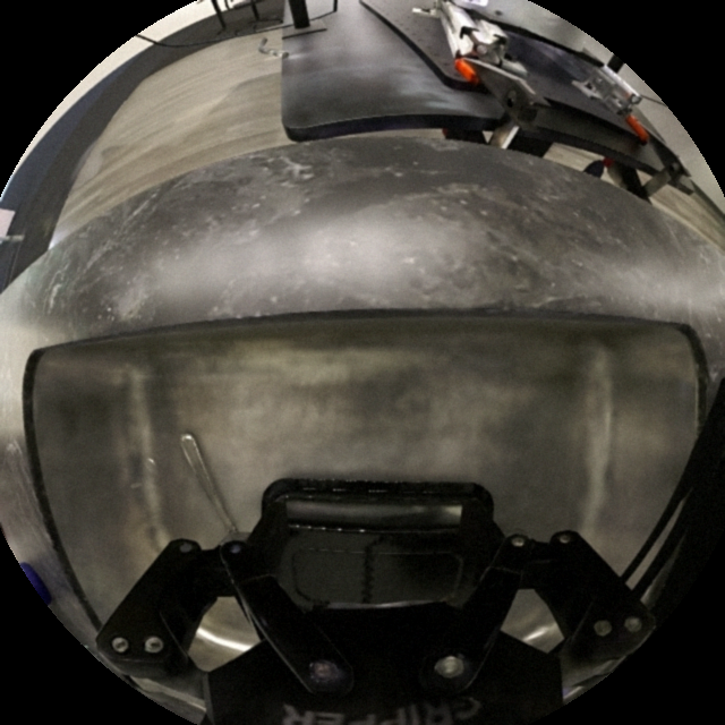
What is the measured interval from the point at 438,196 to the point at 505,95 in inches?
5.50

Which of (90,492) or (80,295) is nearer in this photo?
(80,295)

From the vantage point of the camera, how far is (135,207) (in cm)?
9.9

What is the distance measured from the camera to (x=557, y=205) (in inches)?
3.52

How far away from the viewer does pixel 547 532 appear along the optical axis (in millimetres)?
210

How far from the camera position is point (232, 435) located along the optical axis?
0.232m

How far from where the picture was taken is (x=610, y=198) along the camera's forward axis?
0.089 meters

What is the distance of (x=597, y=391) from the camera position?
211 mm

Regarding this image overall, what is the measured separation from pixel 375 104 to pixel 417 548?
334 millimetres

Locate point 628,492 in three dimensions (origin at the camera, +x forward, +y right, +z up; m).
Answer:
(0.154, 0.258, -0.126)

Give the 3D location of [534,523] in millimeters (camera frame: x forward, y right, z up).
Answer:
(213, 179, -169)

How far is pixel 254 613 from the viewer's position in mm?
43

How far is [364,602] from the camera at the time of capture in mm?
172

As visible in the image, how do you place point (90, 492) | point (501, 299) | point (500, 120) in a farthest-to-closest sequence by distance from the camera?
point (90, 492), point (500, 120), point (501, 299)

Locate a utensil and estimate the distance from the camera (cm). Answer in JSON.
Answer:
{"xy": [201, 471], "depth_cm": 22.5}

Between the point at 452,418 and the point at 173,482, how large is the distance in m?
0.296

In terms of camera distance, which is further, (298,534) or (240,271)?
(298,534)

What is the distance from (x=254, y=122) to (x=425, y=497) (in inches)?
74.69
